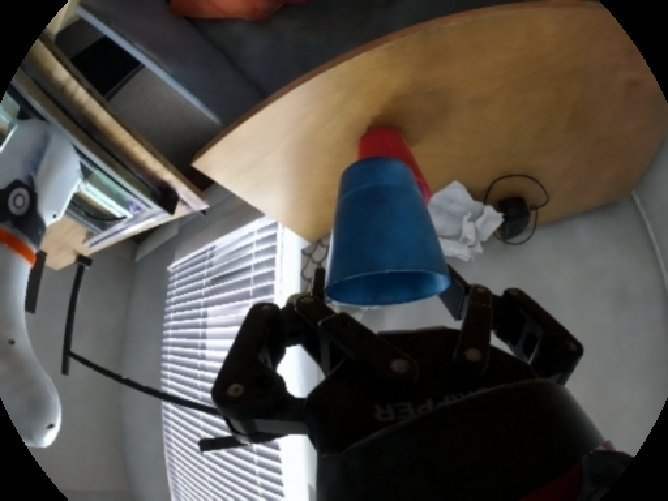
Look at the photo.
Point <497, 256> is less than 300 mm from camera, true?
no
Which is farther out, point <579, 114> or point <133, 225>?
point <133, 225>
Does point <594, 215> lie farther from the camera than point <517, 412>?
yes
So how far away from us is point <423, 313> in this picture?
570 mm
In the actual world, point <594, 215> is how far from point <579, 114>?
418 mm
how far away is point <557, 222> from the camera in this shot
454 mm
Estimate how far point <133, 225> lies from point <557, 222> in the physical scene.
959 mm
